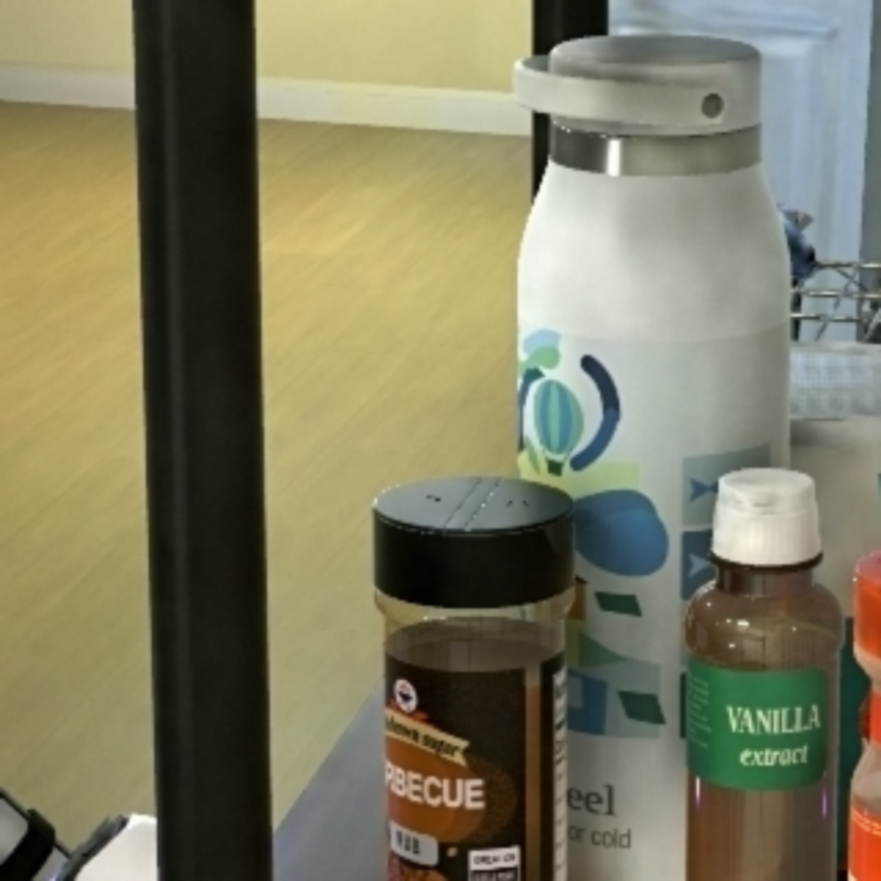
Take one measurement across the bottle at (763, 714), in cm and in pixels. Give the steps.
Real size ≈ 4.2 cm
Opposite edges: (686, 714), (839, 714)
Size in the image = 839 - 686 = 153 px
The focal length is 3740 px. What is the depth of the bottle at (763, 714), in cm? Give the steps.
Depth = focal length × real size / size in the image = 3740 × 4.2 / 153 = 102.7 cm
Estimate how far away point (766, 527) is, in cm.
100.3
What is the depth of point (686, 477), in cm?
103.3
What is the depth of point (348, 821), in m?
1.17
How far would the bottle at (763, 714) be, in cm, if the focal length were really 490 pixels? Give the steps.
Depth = focal length × real size / size in the image = 490 × 4.2 / 153 = 13.5 cm
